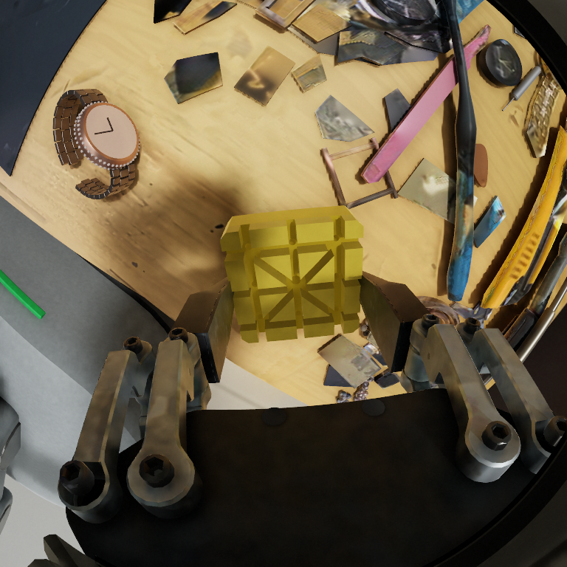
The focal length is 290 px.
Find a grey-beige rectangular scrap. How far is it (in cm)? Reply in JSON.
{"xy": [353, 357], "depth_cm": 19.0}
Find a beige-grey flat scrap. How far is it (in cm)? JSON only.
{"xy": [435, 184], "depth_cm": 14.4}
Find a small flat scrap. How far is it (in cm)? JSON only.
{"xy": [307, 75], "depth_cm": 12.0}
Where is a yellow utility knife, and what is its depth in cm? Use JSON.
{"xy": [546, 227], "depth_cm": 14.5}
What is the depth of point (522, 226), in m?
0.156
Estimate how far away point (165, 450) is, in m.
0.037
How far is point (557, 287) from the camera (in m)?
0.179
